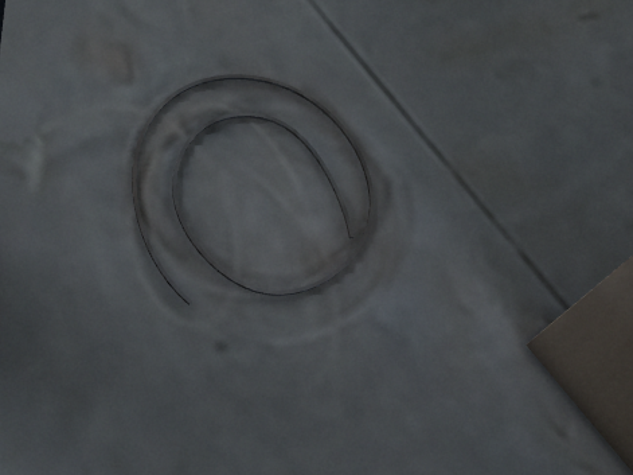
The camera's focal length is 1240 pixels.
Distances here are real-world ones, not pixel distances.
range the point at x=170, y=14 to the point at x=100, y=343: 8 inches.
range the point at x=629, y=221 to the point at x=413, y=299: 5 inches.
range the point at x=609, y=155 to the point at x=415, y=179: 5 inches.
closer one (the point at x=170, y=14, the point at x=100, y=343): The point at x=100, y=343.
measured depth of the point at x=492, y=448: 24 inches.
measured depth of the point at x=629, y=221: 27 inches.
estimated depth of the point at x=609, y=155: 28 inches.
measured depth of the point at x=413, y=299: 25 inches.
